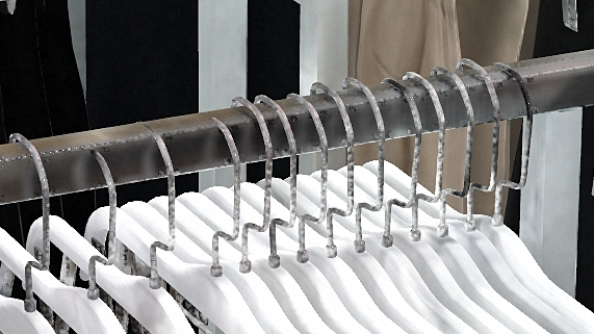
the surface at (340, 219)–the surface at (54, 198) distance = 0.62m.
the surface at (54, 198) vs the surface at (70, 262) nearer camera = The surface at (70, 262).
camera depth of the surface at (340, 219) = 2.36m.
